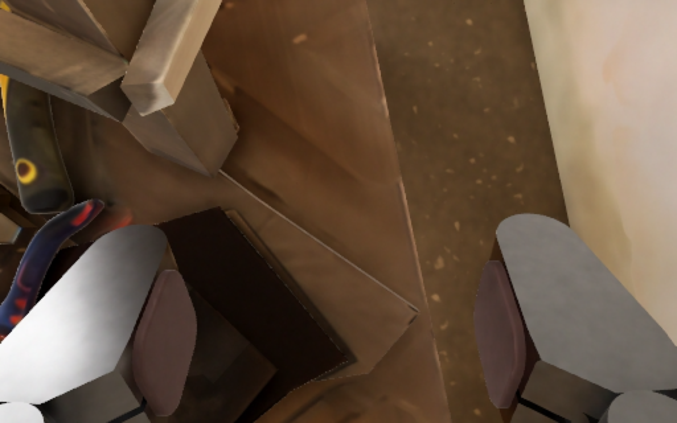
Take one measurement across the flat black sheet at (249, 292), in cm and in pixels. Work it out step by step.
Physical size ≈ 13.2 cm
Edge pixels: (214, 207), (291, 391)
Size in the image = √((291 − 214)² + (391 − 207)²) = 199 px
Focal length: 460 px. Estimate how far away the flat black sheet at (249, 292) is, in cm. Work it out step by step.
Distance from the camera = focal length × physical size ÷ size in the image = 460 × 13.2 ÷ 199 = 30.5 cm
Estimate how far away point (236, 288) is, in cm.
30.0
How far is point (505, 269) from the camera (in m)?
0.11
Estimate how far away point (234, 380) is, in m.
0.29
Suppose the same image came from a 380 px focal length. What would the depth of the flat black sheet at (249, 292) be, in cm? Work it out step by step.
Distance from the camera = focal length × physical size ÷ size in the image = 380 × 13.2 ÷ 199 = 25.2 cm
